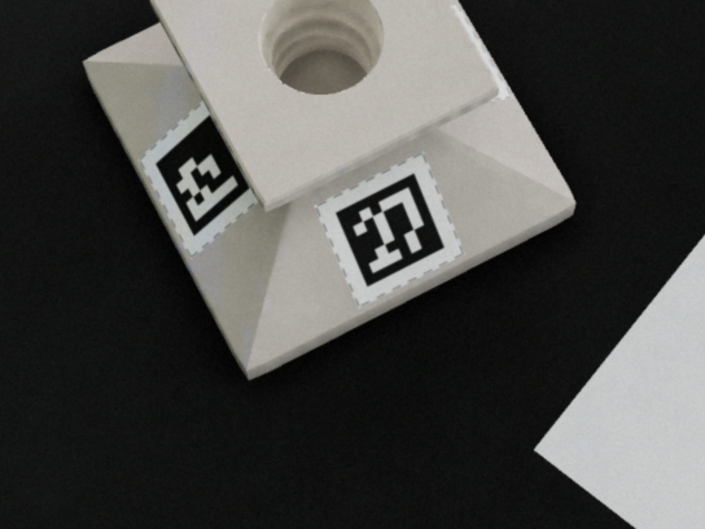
**Question:** How far is the point at (x=353, y=289) from me, looking through this camera?
A) 48.5 cm
B) 32.1 cm
C) 73.2 cm
**Answer:** A

**Question:** What's the z-distance of the point at (x=307, y=407) from the camera?
A) 33.0 cm
B) 49.1 cm
**Answer:** B

**Question:** How far into the scene is the point at (x=27, y=300), counting from the camera?
A) 49.9 cm
B) 25.7 cm
**Answer:** A

